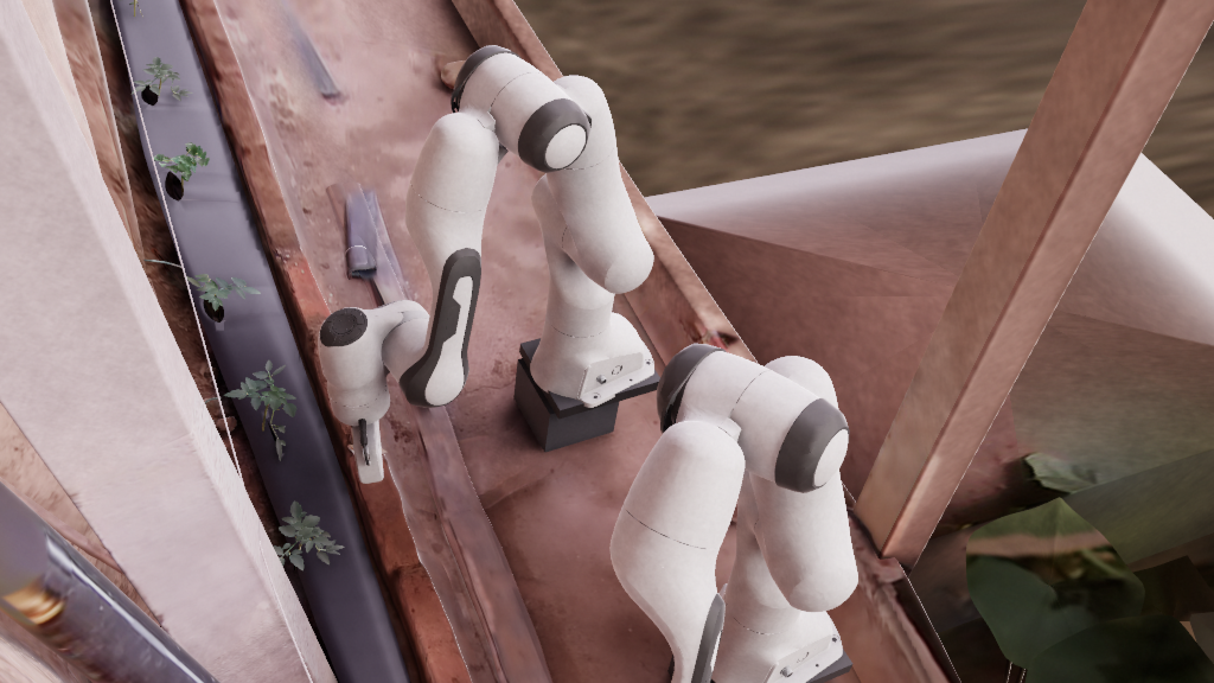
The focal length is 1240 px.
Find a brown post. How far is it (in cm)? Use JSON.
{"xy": [1053, 208], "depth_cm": 147.4}
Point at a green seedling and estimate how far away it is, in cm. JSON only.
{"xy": [312, 530], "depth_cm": 180.4}
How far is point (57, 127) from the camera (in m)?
0.89
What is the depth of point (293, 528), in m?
1.80
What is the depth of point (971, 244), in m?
2.81
